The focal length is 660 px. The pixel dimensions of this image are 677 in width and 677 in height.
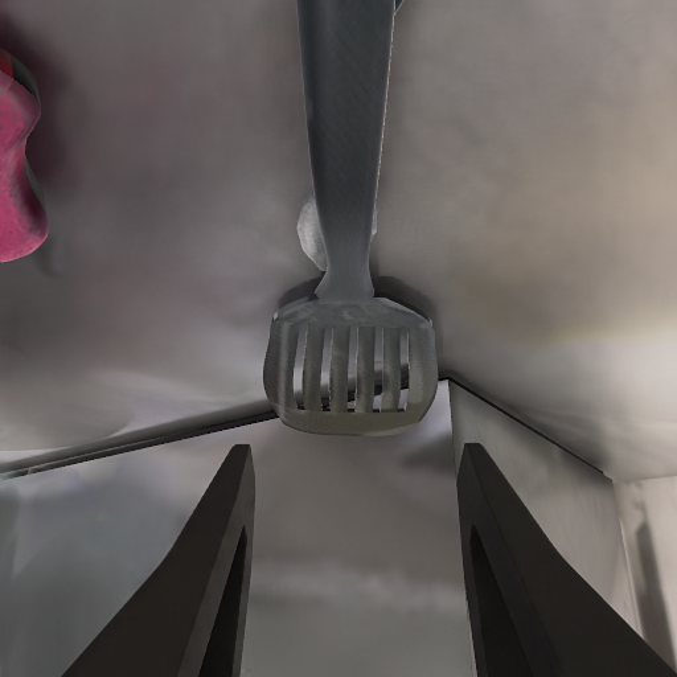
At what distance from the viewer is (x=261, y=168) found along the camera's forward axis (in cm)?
20.9

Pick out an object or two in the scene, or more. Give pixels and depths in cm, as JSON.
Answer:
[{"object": "dark grey slotted spatula", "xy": [335, 103], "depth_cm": 14.9}]

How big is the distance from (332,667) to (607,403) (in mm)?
238

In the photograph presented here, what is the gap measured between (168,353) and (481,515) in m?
0.262

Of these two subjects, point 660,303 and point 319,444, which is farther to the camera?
point 319,444

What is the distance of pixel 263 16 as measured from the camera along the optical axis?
0.517 ft

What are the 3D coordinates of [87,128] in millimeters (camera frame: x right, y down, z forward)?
(-73, -61, 192)

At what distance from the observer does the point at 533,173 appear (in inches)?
8.39

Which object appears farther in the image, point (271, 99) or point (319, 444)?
point (319, 444)

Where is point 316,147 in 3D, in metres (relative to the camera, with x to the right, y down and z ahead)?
(-0.005, -0.047, 0.161)

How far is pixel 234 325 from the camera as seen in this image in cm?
31.7

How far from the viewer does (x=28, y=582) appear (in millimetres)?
522

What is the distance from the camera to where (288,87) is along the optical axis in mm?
178

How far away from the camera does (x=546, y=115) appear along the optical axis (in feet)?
0.620

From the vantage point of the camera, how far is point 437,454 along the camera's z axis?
0.354m

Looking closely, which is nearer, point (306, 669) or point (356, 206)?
point (356, 206)

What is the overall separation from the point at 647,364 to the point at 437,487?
13.8 centimetres

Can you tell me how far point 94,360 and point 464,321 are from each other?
0.197 metres
